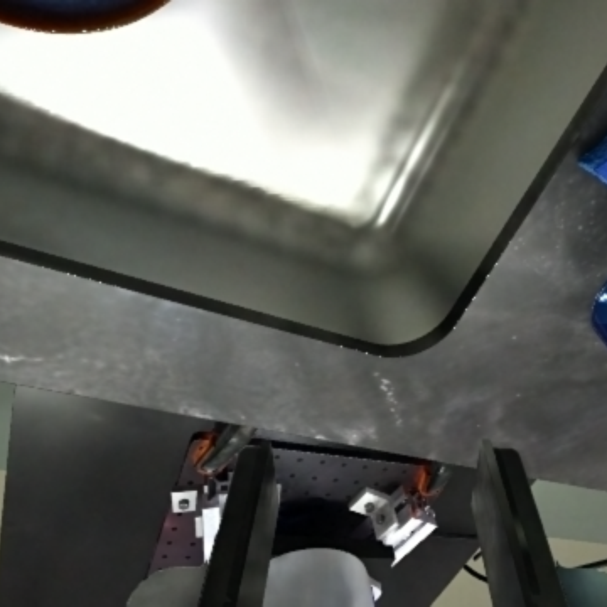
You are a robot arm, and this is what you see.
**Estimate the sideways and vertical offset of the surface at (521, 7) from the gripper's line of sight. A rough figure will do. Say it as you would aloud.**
right: eleven centimetres, then up: nine centimetres

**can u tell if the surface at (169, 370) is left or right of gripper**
left

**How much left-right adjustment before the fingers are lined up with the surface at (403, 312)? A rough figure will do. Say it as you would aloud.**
right: three centimetres

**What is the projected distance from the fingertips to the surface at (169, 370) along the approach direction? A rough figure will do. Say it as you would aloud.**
seventeen centimetres

